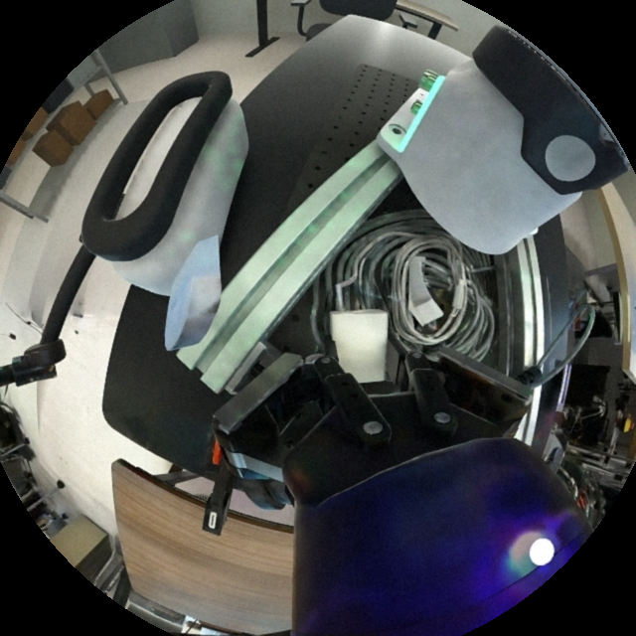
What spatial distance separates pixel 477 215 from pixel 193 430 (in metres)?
0.291

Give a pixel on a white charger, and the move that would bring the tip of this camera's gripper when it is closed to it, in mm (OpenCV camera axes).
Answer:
(358, 341), offset (-2, -5, -18)

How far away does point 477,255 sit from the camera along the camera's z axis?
0.206 metres

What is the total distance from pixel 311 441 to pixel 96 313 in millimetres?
1375

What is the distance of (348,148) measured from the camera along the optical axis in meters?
0.215

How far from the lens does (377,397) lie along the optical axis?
3.71 inches

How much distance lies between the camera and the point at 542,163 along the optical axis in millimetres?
68

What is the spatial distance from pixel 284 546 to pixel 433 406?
0.311 m

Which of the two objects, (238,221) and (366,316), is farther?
(238,221)

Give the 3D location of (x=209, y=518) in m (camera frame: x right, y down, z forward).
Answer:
(-0.089, 0.165, 0.135)

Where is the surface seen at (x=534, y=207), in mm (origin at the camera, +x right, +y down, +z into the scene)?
(140, -72, 98)

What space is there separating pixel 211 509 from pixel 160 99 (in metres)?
0.323

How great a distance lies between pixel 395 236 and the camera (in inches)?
7.73

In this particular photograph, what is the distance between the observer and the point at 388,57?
27.8 centimetres

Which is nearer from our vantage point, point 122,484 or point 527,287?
point 527,287

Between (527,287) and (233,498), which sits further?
(233,498)

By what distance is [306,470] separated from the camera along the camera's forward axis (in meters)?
0.061

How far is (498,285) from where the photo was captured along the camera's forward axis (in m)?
0.207
